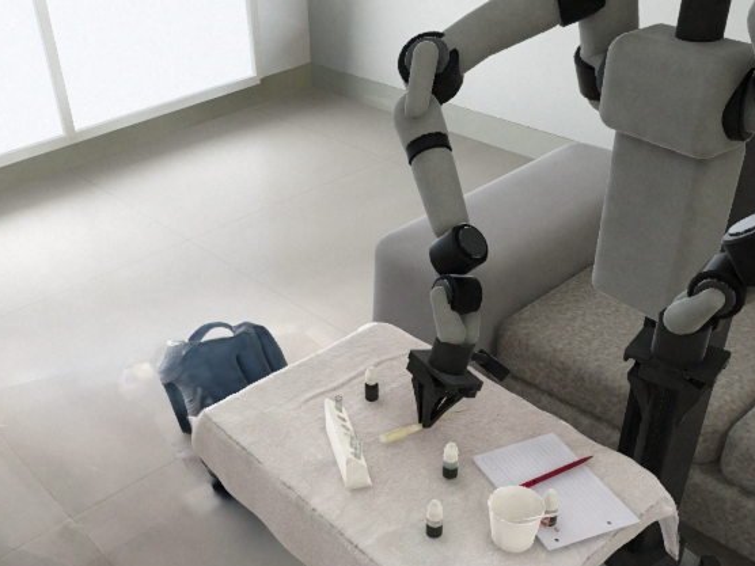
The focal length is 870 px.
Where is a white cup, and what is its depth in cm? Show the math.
Pixel: (530, 501)
Opposite edges: (516, 485), (516, 552)
Size in pixels = 552 - 485 = 67 px
True size ≈ 8.4 cm
Distance from the camera = focal length * true size / size in pixels = 870 * 8.4 / 67 = 109.1 cm
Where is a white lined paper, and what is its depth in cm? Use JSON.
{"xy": [576, 490], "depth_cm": 117.8}
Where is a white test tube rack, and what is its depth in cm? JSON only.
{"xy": [348, 462], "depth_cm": 118.4}
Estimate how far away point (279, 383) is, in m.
1.426
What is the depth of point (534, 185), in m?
2.417
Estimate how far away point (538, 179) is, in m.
2.443
